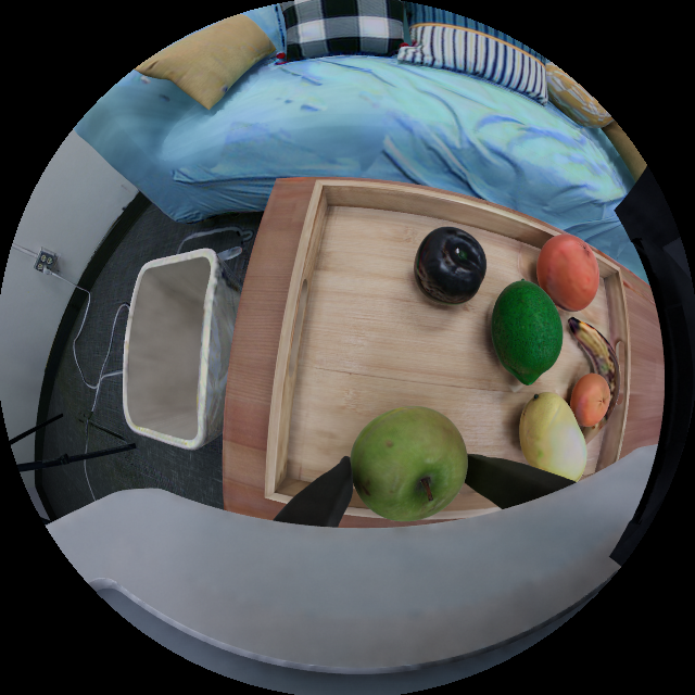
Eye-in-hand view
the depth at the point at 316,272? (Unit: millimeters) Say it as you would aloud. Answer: two hundred sixteen millimetres
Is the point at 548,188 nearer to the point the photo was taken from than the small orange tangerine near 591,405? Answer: no
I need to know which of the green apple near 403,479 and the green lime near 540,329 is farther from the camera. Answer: the green lime
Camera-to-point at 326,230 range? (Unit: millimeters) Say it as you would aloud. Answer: two hundred twenty millimetres
